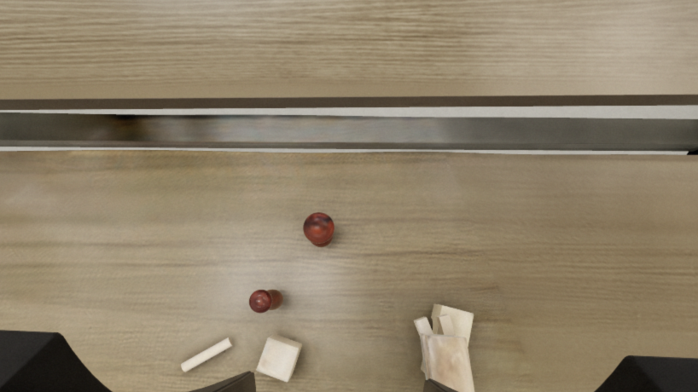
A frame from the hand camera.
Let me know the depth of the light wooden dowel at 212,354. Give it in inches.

13.1 in

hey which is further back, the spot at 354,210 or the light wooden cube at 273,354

the spot at 354,210

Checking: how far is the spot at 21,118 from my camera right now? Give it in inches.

15.4 in

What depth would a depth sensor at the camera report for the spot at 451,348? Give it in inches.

11.2 in

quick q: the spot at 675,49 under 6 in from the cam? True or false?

false

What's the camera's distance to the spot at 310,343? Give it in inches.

13.6 in

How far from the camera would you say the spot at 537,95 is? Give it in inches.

10.7 in

